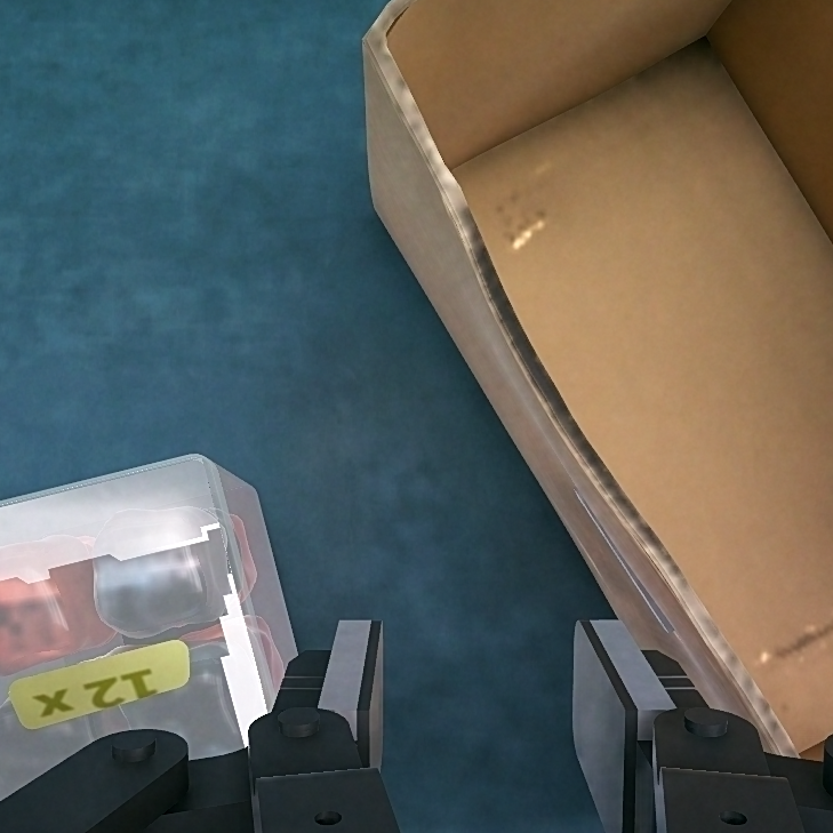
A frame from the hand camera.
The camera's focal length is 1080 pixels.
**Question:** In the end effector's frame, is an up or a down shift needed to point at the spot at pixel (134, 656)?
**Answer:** Down.

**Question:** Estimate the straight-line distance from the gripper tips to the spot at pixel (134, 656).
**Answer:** About 0.104 m.

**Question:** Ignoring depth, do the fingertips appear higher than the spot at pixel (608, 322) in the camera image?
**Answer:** No.

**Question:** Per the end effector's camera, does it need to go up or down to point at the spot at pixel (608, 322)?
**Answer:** Up.

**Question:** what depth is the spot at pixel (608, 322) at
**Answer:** About 0.355 m.

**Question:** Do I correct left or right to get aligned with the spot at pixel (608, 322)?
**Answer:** Right.

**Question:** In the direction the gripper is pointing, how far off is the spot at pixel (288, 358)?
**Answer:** About 0.198 m.

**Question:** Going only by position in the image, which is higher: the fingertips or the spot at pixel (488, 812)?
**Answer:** The fingertips.

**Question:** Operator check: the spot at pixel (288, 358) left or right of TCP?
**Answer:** Left.

